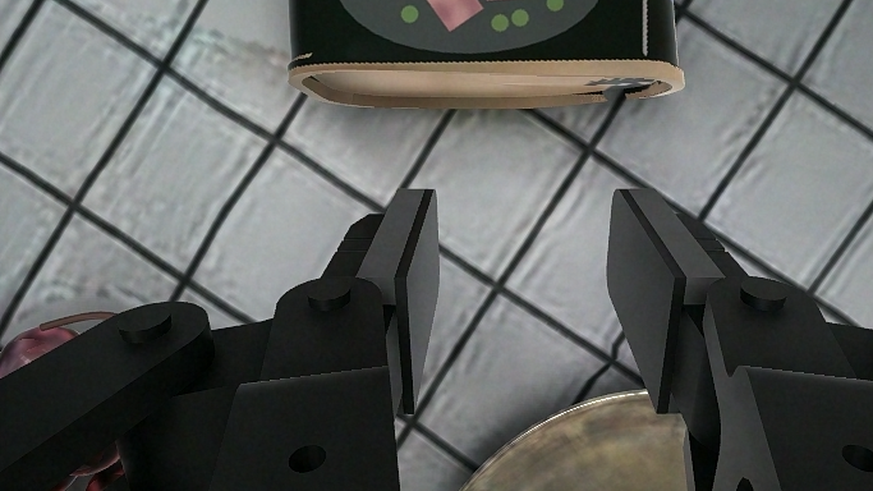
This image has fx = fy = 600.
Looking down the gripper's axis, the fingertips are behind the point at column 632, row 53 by 3 cm.
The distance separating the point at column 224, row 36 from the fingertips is 12 cm.
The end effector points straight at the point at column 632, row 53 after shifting 2 cm right and 3 cm up.
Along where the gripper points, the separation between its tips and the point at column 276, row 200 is 6 cm.
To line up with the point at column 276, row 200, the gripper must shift left.
